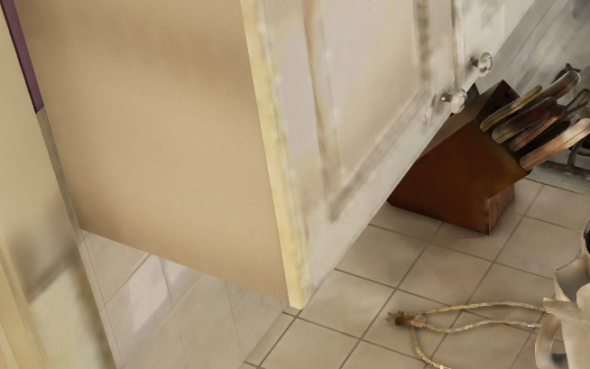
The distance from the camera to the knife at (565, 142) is 197 cm.
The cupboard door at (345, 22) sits 138 cm from the camera.
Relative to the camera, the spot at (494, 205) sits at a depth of 217 cm.
